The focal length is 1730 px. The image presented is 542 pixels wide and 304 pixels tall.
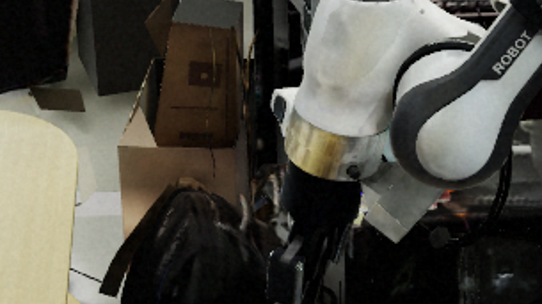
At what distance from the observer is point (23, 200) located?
5.483ft

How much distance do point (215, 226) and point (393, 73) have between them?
1311 millimetres

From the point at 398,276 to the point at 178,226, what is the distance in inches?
14.67

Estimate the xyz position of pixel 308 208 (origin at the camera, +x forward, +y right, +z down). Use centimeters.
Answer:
(153.9, 3.3, 5.1)

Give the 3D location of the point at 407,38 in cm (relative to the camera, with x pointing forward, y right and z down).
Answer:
(146.4, 11.6, -9.7)

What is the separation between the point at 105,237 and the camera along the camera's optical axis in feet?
11.747

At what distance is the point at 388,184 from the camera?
4.977ft

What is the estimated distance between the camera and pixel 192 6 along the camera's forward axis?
319.2cm

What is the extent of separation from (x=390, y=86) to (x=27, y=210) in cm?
39.0

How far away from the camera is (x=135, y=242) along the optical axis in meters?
3.013

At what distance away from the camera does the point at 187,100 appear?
10.480 feet

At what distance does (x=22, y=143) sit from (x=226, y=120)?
1490 millimetres

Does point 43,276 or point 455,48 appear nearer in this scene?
point 455,48

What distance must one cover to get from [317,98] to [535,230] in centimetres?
139.2

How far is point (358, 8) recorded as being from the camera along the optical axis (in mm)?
1438

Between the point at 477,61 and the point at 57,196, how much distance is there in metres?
0.490

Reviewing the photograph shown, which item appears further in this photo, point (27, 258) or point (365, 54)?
point (27, 258)

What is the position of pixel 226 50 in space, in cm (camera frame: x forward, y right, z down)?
(311.7, -8.0, -18.2)

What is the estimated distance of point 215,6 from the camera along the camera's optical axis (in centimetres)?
323.8

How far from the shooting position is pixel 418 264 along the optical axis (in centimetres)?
282.1
